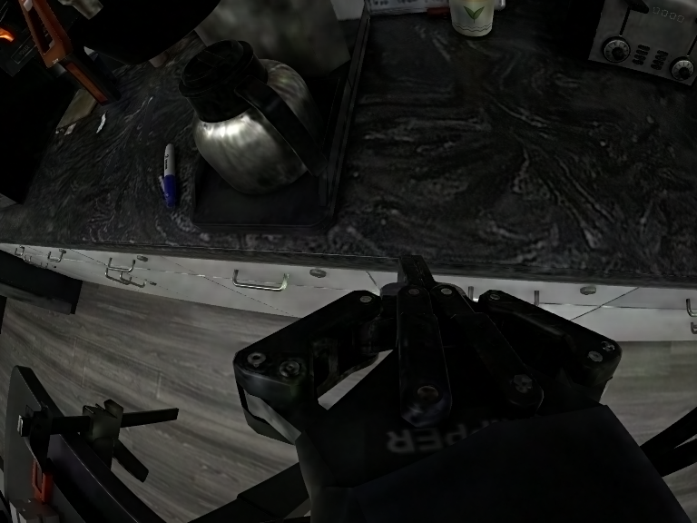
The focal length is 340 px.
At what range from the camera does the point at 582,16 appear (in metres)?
0.330

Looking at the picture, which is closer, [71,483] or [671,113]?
[71,483]

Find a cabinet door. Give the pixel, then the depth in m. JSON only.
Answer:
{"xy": [202, 291], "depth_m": 0.949}

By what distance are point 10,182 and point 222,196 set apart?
0.954 meters

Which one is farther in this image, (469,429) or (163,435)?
(163,435)

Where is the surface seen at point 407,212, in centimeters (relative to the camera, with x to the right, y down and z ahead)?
(6.9, -5.7, 39.9)

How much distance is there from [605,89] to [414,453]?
1.920 ft

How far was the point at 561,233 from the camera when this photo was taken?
34.2 centimetres

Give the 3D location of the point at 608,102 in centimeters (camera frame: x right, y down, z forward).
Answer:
(39.1, -24.0, 37.2)

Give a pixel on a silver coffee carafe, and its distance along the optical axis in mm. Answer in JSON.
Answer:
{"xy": [262, 135], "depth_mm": 352}

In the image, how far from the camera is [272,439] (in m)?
1.199

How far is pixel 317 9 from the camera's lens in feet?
1.151

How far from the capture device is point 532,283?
0.417 meters

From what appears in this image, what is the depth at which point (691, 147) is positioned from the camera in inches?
12.36

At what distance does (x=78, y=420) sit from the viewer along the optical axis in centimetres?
24.9

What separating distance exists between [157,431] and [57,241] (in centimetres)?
115.3

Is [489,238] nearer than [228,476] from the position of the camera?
Yes

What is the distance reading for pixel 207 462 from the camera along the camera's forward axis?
4.027ft

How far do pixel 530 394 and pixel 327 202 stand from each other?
35.9 cm
